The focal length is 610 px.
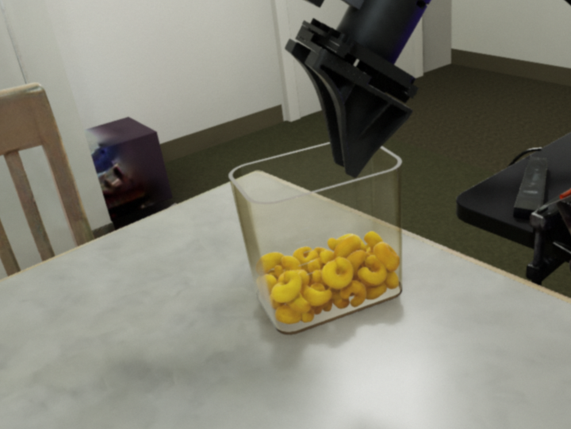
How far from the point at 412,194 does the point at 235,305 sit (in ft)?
6.277

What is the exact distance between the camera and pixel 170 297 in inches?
27.79

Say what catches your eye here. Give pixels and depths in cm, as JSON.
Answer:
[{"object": "clear container", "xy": [316, 259], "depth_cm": 58.3}, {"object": "chair", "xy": [0, 129], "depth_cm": 107.0}]

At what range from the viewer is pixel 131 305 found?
0.702 m

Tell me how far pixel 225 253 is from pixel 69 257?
0.686 ft

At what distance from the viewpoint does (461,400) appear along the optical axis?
0.510 m

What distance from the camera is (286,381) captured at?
560 mm

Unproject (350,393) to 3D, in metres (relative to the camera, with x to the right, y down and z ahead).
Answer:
(0.058, 0.157, 0.535)

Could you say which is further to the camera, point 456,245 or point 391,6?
point 456,245

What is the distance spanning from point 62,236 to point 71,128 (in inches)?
15.55

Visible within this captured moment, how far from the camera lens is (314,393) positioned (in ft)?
1.777

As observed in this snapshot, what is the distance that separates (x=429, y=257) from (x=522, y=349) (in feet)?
0.589

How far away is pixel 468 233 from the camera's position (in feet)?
7.102

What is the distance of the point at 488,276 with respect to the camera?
65.8 cm

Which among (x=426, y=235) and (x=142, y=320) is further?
(x=426, y=235)

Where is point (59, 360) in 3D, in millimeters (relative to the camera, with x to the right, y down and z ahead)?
(-226, 146, 633)

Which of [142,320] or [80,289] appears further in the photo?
[80,289]

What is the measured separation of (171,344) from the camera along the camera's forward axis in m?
0.631
